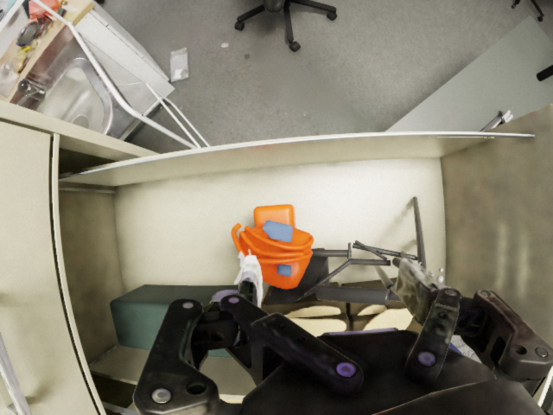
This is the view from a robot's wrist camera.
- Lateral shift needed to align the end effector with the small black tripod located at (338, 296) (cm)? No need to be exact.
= 3 right
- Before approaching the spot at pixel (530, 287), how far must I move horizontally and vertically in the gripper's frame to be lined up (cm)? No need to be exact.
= 26 right, 6 down
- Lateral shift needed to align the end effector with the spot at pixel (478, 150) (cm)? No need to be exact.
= 26 right
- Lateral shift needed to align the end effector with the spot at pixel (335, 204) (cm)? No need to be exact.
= 7 right
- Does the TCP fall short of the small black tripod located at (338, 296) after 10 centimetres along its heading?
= No
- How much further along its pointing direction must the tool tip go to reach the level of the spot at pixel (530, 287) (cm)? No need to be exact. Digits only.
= 3
